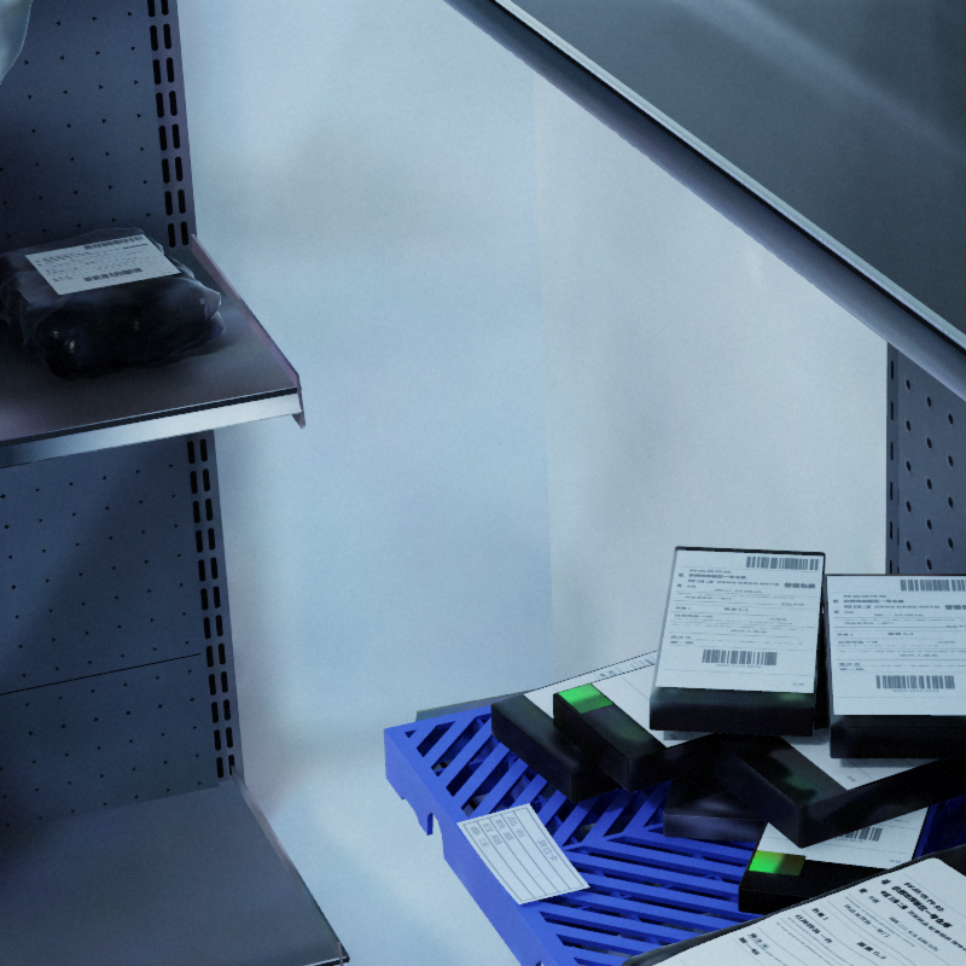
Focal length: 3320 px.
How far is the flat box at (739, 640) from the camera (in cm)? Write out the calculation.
Real size: about 8.0 cm
Endpoints: (660, 636), (819, 646)
Size in pixels = sqrt((819 - 660)^2 + (646 - 636)^2) = 159 px
Depth = focal length * real size / size in pixels = 3320 * 8.0 / 159 = 167.0 cm
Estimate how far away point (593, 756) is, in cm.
163.7
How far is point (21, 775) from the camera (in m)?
2.526
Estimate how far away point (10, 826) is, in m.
2.540
